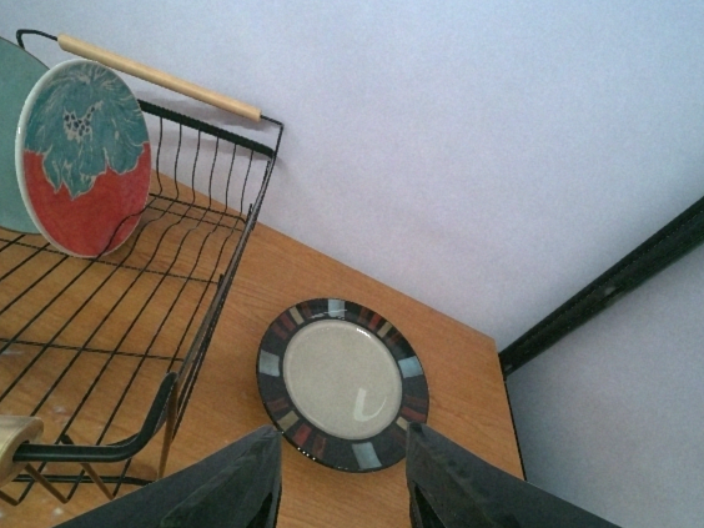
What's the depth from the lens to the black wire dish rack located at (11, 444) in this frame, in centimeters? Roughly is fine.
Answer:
8cm
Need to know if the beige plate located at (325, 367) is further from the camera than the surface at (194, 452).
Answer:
Yes
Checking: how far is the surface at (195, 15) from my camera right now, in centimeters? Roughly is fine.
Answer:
39cm
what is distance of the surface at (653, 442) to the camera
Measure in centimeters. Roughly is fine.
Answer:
30cm
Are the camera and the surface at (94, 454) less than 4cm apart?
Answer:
No
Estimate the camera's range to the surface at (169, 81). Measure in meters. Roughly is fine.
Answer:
0.38m
